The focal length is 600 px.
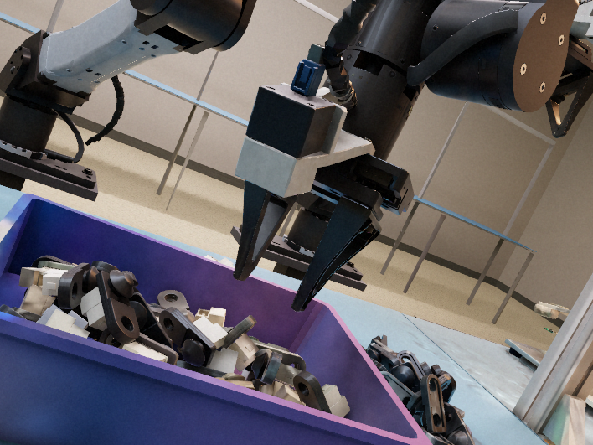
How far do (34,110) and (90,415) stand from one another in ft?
1.735

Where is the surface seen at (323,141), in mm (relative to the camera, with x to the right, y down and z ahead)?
(13, -40, 295)

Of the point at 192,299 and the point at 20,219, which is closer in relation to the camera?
the point at 20,219

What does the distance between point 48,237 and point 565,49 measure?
14.51 inches

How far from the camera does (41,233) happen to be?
0.448 m

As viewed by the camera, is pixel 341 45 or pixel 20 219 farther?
pixel 20 219

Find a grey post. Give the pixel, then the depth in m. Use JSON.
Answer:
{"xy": [559, 373], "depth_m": 0.628}

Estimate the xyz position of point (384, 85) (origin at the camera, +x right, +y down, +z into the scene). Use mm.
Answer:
(51, -80, 353)

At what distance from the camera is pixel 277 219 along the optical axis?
398mm

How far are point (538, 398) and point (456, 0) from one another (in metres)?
0.472

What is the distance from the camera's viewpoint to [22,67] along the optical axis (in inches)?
26.89

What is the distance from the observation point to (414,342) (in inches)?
29.99

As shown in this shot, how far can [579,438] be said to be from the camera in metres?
0.609

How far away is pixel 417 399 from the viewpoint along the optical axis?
0.500 metres

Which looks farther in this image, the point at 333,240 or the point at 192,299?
the point at 192,299

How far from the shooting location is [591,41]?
0.605 meters

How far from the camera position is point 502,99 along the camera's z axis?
317mm

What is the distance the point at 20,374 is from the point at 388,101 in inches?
9.50
